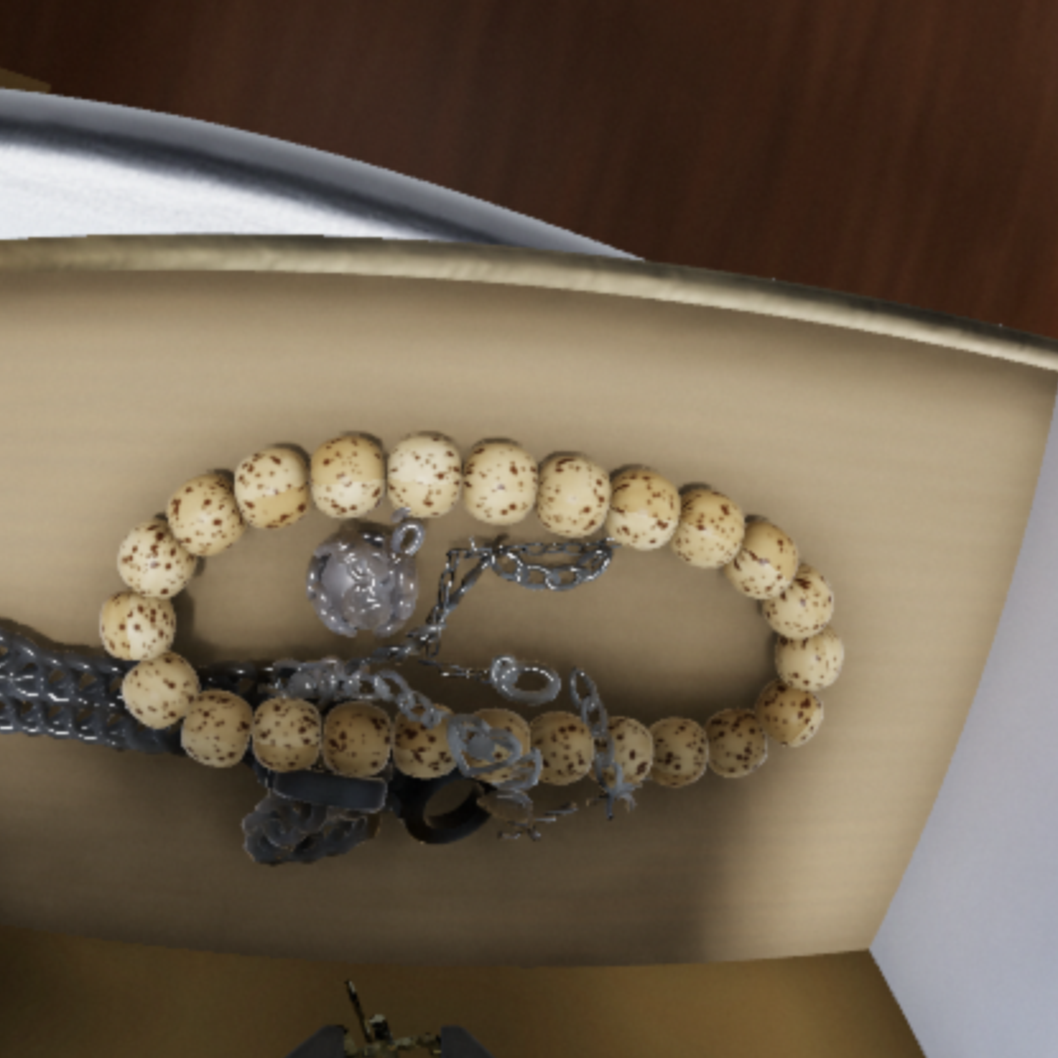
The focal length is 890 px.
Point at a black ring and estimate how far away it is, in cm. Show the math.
Pixel: (363, 794)
Edge pixels: (267, 775), (384, 798)
Size in the image = sqrt((384 - 267)^2 + (798 - 775)^2) = 119 px
True size: about 1.6 cm
Distance = focal length * true size / size in the image = 890 * 1.6 / 119 = 12.0 cm
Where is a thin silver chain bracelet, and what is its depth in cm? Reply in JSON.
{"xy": [511, 796], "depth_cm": 11.5}
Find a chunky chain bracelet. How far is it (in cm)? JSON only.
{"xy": [42, 694], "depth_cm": 11.7}
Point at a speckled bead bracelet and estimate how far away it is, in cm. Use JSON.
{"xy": [791, 608], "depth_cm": 10.7}
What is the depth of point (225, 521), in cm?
10.2
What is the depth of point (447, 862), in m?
0.14
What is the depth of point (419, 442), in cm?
10.1
